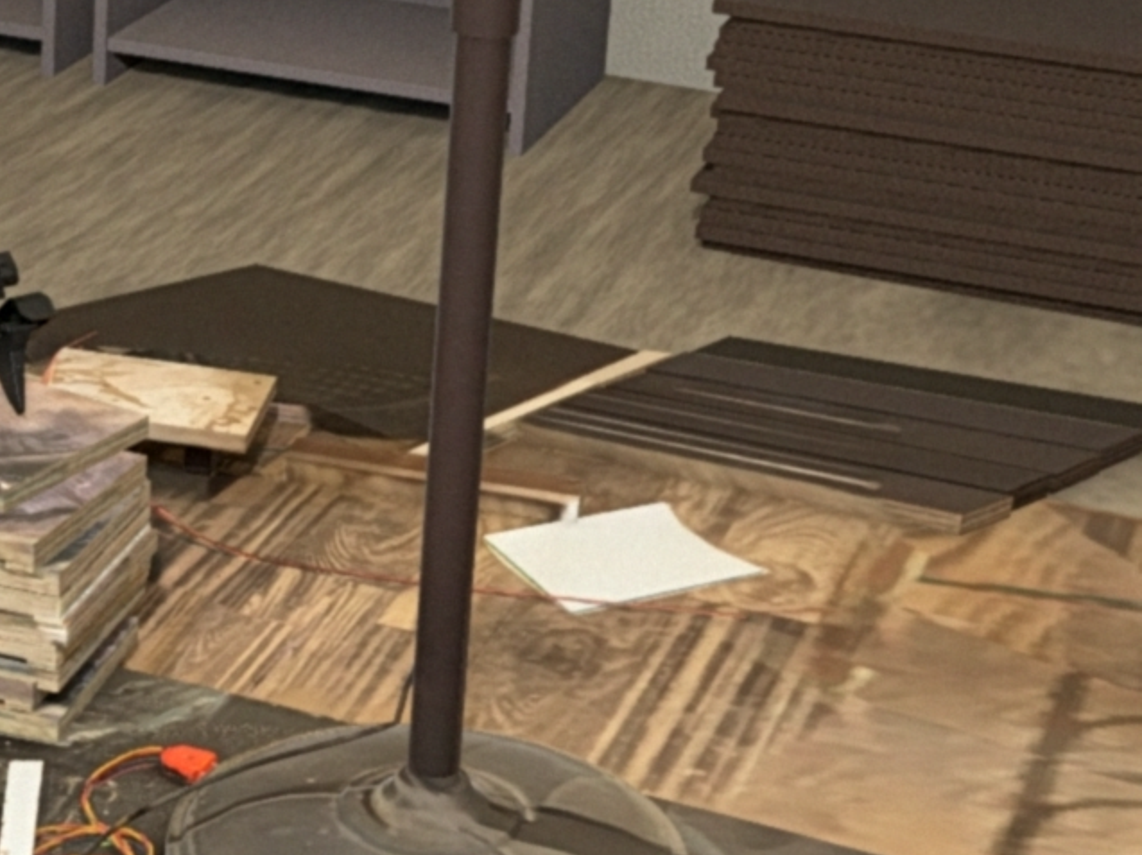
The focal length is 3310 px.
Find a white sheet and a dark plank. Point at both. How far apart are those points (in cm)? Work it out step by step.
White sheet: pixel (651, 542), depth ≈ 326.7 cm
Dark plank: pixel (585, 434), depth ≈ 345.6 cm
Difference in the image plane ≈ 10.8 cm
Depth difference = 345.6 - 326.7 = 18.9 cm
Total distance = √(difference in the image plane² + depth difference²) = √(10.8² + 18.9²) = 21.8 cm
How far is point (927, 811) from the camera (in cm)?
280.2
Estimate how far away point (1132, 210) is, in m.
3.851
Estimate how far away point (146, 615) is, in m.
3.072
